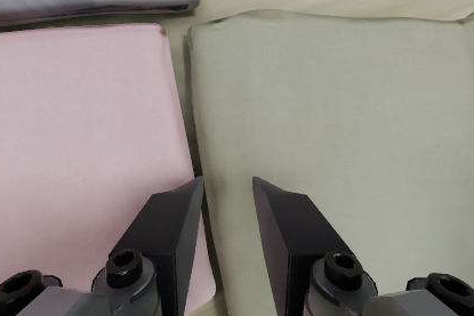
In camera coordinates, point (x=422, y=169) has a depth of 13.8 cm.
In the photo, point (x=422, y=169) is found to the right of the gripper.
